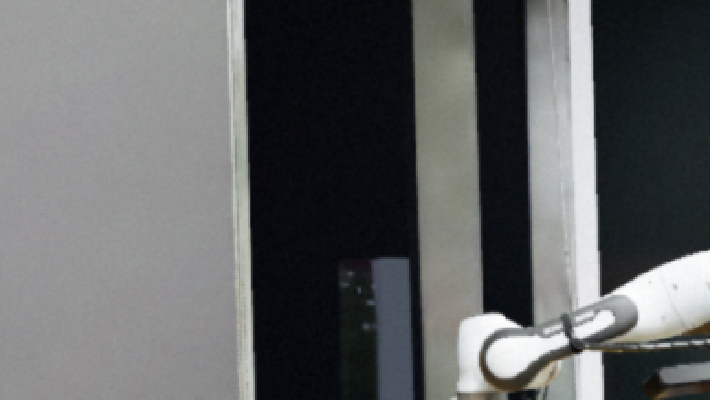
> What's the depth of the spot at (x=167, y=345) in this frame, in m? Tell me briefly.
Roughly 1.13 meters.
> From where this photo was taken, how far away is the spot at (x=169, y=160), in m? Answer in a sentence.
The camera is 1.16 meters from the spot at (x=169, y=160).
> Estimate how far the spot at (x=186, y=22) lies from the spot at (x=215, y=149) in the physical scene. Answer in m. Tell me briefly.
0.18 meters or so.
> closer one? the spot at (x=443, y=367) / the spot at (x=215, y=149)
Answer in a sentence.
The spot at (x=215, y=149) is the nearer one.
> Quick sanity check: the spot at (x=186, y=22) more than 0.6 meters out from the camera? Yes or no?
Yes.
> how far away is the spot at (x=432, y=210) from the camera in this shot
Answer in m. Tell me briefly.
Depth: 2.21 meters.
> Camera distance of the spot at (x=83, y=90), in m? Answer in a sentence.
I'd say 1.05 meters.
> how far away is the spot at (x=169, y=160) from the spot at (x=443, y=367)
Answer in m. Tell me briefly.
roughly 1.22 meters
